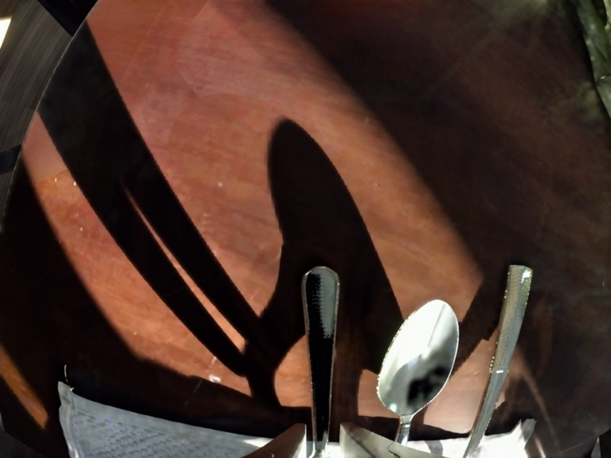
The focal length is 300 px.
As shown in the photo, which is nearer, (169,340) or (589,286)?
(169,340)

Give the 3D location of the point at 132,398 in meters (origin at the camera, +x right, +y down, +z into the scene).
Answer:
(-0.078, 0.076, 0.104)

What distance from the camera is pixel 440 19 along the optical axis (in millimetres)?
117

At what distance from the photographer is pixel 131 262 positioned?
0.105 m

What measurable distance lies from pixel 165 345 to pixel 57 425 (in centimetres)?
10.2

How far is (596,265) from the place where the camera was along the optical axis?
0.418ft

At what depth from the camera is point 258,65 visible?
0.359 ft

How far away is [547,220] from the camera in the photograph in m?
0.122

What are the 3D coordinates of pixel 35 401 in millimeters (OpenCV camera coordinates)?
(-152, 97, 98)

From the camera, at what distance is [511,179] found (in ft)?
0.393

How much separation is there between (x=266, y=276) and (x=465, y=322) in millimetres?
91

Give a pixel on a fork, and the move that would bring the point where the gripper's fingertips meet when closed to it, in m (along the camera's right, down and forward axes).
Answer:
(505, 350), offset (0.089, -0.025, 0.009)

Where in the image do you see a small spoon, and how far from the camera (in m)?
(320,291), 0.108 m

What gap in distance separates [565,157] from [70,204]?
0.257m

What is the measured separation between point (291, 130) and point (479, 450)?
195mm

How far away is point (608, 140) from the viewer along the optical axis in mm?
130

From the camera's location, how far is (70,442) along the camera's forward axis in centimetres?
9.4

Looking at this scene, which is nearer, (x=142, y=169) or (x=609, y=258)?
(x=142, y=169)

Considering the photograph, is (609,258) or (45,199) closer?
(45,199)
